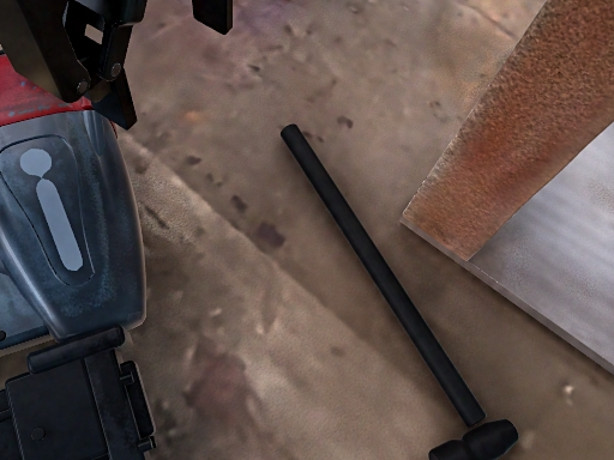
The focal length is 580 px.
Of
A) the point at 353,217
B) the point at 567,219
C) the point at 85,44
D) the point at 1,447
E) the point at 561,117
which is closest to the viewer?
the point at 85,44

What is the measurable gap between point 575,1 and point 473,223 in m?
0.162

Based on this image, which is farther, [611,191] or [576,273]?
[611,191]

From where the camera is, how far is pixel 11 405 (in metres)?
0.297

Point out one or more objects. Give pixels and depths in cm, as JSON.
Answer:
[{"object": "black hammer", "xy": [393, 297], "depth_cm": 37.1}]

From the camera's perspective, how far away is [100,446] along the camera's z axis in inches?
11.69

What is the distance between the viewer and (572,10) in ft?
0.712

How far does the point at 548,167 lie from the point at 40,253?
268 mm

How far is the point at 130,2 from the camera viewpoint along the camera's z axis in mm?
213

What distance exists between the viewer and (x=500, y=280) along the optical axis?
1.277ft

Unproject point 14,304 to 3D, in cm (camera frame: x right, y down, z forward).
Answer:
(-15.9, 4.1, 31.4)

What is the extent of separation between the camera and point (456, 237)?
37.8cm

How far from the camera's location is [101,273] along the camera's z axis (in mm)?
317

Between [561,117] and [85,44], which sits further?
[561,117]

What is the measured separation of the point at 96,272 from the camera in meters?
0.316

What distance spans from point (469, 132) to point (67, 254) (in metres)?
0.224

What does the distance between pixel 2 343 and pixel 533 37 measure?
29.9cm

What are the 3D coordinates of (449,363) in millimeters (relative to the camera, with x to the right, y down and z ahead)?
(88, 83, 357)
